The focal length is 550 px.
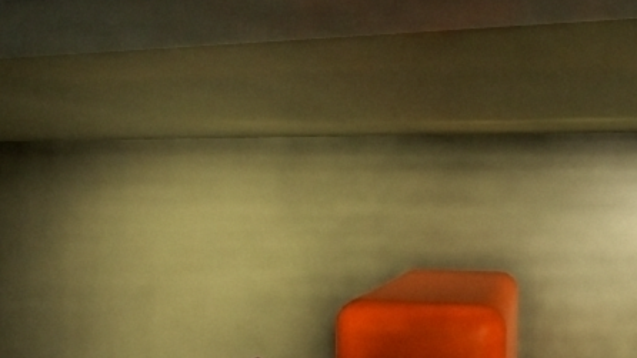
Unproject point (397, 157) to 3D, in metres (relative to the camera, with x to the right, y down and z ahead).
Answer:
(0.042, -0.010, 0.269)

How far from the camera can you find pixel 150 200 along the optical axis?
32.3cm

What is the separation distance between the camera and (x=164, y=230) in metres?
0.319

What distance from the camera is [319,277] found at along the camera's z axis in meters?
0.283

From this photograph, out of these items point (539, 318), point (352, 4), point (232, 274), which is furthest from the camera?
point (232, 274)

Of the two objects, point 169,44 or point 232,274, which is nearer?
point 169,44

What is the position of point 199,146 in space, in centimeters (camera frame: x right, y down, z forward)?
(-5.8, -1.6, 31.3)

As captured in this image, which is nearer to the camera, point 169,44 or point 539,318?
point 169,44

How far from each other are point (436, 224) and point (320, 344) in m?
0.086

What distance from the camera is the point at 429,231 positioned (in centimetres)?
26.1

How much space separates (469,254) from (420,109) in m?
0.096

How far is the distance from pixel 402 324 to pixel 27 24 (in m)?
0.143

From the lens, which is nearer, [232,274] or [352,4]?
[352,4]

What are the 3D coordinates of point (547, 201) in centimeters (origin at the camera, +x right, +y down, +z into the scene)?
(10.8, 1.1, 23.9)

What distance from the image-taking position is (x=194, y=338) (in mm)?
310

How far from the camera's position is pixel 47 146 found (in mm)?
351

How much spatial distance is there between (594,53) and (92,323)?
310 millimetres

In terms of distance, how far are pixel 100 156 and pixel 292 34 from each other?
1.038 ft

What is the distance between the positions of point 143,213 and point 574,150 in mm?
229

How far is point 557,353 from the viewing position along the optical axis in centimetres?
23.4

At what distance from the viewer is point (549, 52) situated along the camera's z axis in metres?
0.109

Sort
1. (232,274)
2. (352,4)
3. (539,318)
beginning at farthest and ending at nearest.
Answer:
(232,274), (539,318), (352,4)

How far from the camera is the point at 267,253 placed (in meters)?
0.295
